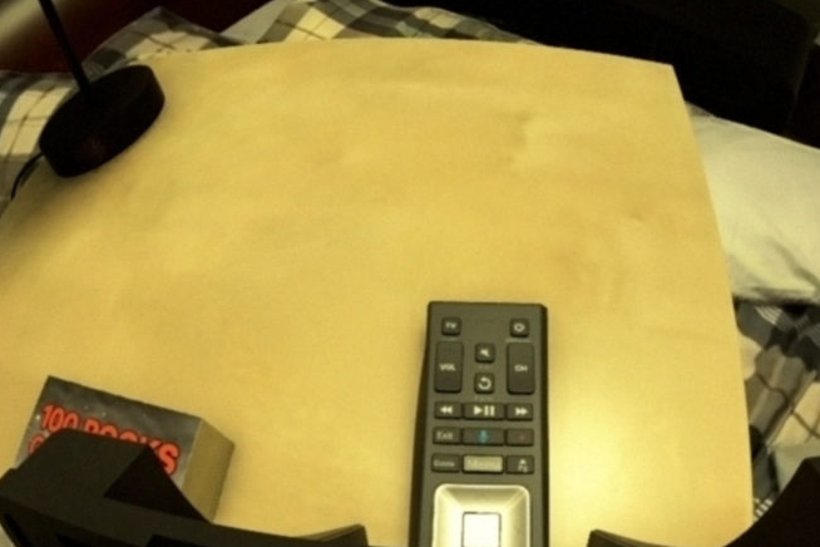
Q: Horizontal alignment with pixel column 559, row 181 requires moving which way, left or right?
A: Right.
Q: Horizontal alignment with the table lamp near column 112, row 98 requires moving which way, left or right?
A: Left.
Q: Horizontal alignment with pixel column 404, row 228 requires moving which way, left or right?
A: Left.
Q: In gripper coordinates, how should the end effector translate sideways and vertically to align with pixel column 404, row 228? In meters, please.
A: 0.042 m left / 0.065 m up.
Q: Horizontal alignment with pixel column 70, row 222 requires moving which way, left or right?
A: Left.
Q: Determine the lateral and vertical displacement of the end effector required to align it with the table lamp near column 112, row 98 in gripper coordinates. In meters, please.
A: 0.304 m left / 0.165 m up.
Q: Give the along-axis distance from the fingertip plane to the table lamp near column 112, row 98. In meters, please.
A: ~0.233 m.
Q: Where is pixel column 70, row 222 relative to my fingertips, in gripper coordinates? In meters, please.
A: 0.297 m left / 0.078 m up / 0.158 m forward.
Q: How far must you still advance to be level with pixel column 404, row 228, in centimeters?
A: ~14.5 cm.
